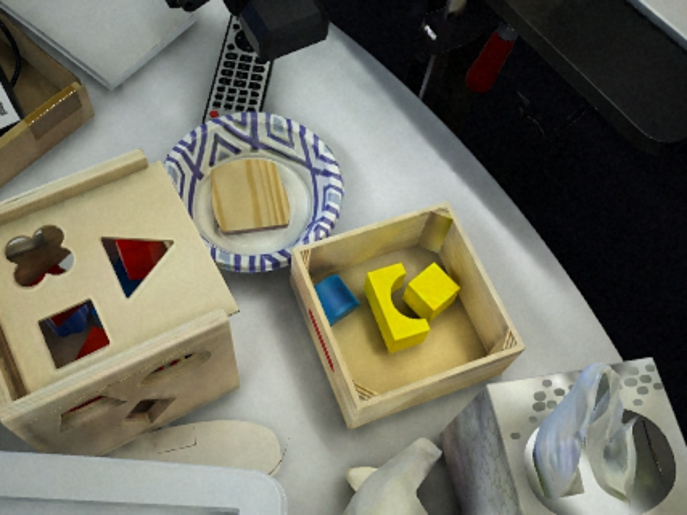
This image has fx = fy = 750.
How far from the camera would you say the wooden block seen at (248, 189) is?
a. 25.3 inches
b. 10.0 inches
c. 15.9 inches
a
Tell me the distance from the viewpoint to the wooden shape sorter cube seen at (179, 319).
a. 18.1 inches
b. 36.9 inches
a
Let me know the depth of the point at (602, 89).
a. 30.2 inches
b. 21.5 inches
b
